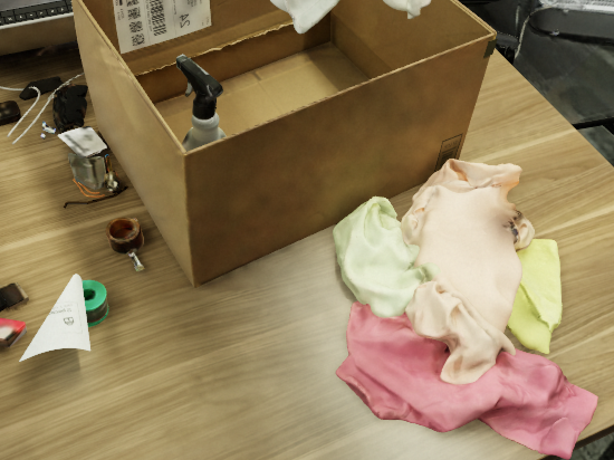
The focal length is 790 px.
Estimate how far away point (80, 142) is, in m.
1.23
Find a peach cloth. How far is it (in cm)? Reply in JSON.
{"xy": [453, 227], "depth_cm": 106.8}
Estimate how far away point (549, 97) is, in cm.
240.3
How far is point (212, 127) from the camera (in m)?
1.03
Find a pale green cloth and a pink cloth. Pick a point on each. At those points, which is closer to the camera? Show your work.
Pale green cloth: pixel (370, 255), depth ≈ 106.4 cm
Pink cloth: pixel (512, 402), depth ≈ 92.8 cm
Depths: 92.8 < 106.4
Closer: pink cloth
